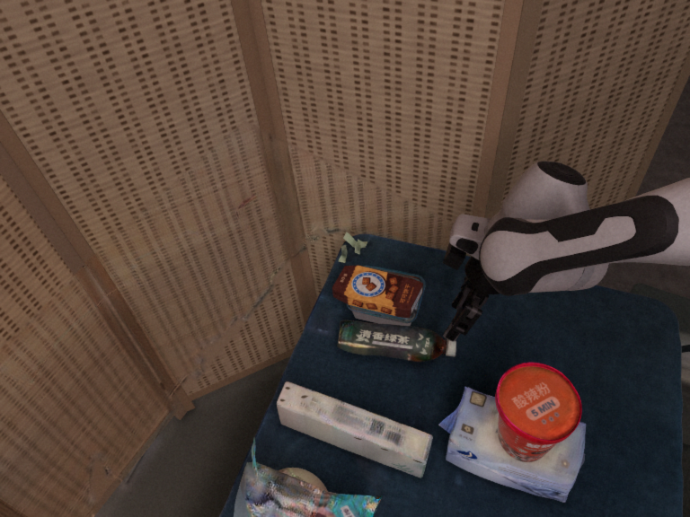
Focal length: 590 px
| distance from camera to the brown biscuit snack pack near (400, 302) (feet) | 3.7 |
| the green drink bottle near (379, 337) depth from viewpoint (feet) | 3.7 |
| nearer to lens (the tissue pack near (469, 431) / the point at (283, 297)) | tissue pack near (469, 431) |
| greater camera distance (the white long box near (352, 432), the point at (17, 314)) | point at (17, 314) |
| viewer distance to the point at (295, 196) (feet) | 4.9 |
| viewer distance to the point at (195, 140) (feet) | 4.2 |
